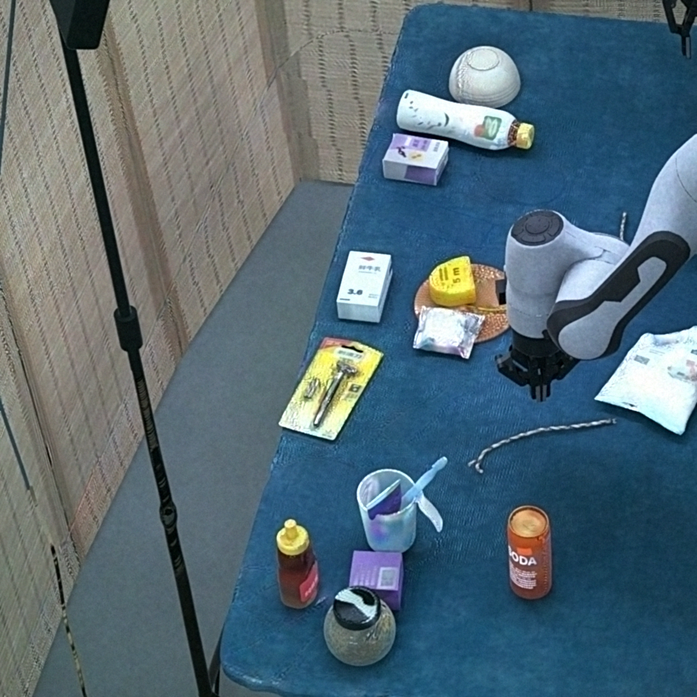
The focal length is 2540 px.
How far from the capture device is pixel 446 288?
384.9 centimetres

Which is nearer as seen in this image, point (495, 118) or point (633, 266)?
point (633, 266)

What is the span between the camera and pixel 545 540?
3410 mm

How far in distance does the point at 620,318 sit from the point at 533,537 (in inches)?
12.91

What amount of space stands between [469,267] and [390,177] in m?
0.272

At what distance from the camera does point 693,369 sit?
3.713 meters

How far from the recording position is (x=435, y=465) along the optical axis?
346.1 centimetres

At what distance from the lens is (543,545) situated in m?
3.413

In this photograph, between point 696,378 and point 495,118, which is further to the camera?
point 495,118

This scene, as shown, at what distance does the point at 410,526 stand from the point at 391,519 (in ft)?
0.155

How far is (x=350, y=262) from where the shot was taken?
3.900 metres

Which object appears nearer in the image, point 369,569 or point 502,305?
point 369,569

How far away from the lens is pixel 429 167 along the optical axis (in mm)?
4025

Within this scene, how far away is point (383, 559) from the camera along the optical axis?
350.9 centimetres

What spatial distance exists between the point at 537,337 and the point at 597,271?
0.539 ft

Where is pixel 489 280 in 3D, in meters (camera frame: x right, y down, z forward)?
(0.216, -0.105, 3.900)

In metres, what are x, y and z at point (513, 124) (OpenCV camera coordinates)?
(0.263, -0.356, 4.057)
